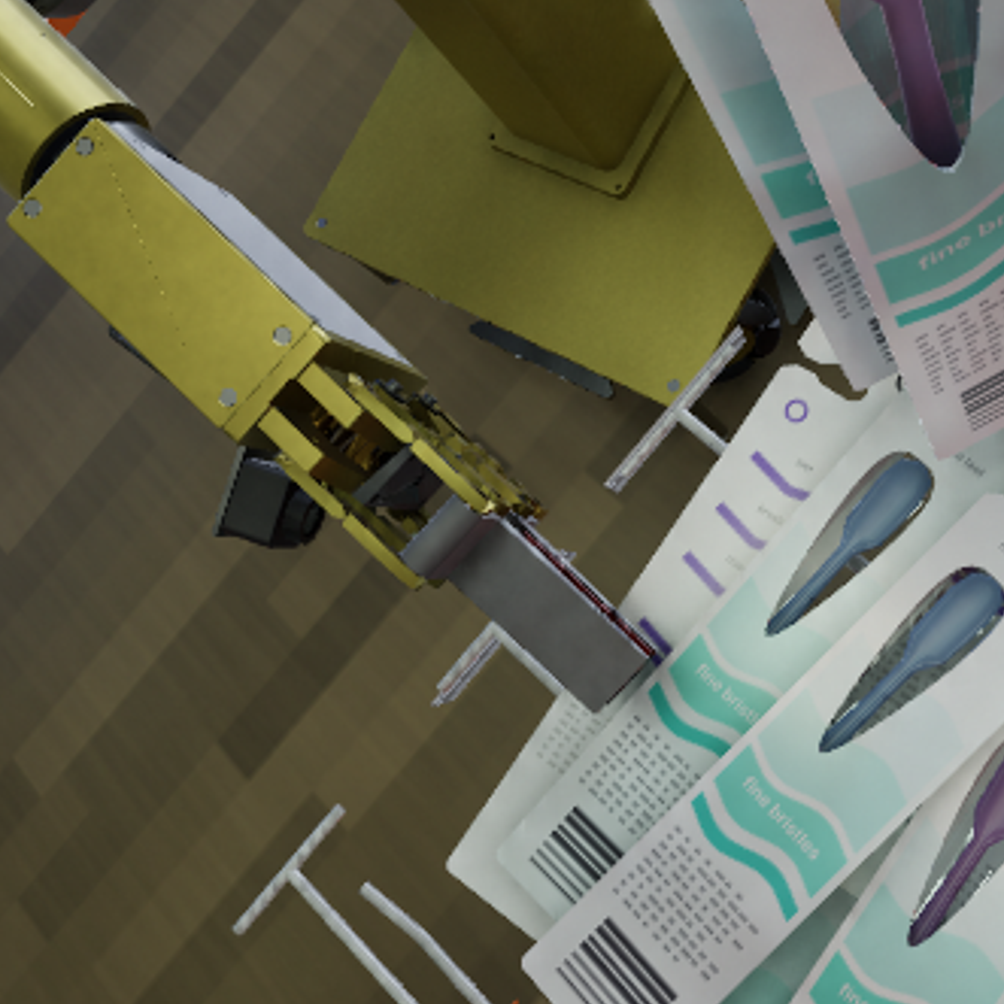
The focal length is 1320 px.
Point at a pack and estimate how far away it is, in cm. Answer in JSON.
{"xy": [950, 969], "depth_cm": 39.2}
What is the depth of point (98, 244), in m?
0.370
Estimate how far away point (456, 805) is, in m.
1.508
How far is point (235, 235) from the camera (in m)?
0.386
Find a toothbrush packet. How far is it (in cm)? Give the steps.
Position in the image: (911, 702)
Opposite edges: (779, 698), (903, 821)
Span in the image = √((903 - 779)² + (821 - 698)²) = 175 px
Physical span ≈ 5.2 cm
Depth = focal length × physical span / span in the image = 1320 × 5.2 / 175 = 39.2 cm
